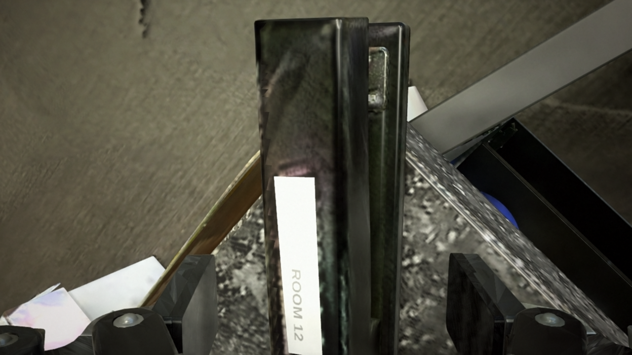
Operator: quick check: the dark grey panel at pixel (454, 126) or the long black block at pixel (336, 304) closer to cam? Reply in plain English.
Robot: Looks like the long black block.
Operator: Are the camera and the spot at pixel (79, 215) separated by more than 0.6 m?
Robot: Yep.
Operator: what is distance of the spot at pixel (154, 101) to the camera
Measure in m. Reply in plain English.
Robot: Looks like 1.31 m.
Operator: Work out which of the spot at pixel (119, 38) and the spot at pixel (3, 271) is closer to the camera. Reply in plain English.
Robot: Closer: the spot at pixel (119, 38)
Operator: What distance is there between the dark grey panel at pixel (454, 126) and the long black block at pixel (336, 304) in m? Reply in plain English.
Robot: It comes to 0.10 m.
